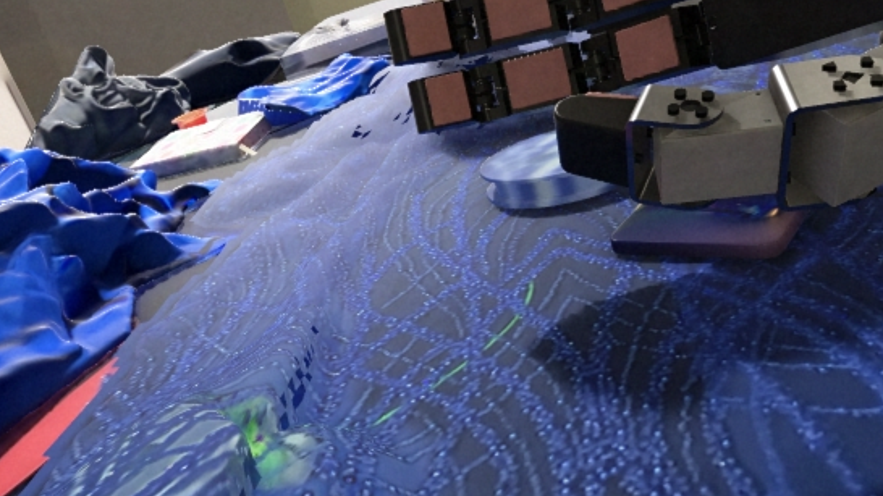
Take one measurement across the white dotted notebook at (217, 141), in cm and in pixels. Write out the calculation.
Actual size ~ 16.9 cm
Opposite edges: (136, 162), (274, 127)
Size in the image = sqrt((274 - 136)**2 + (162 - 127)**2) = 142 px
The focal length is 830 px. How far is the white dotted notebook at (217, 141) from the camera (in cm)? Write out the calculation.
Depth = focal length * actual size / size in the image = 830 * 16.9 / 142 = 98.8 cm
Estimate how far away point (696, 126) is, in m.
0.252
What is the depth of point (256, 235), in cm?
59.6
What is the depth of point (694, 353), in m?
0.331
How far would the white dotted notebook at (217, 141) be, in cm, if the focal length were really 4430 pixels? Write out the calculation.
Depth = focal length * actual size / size in the image = 4430 * 16.9 / 142 = 527.2 cm
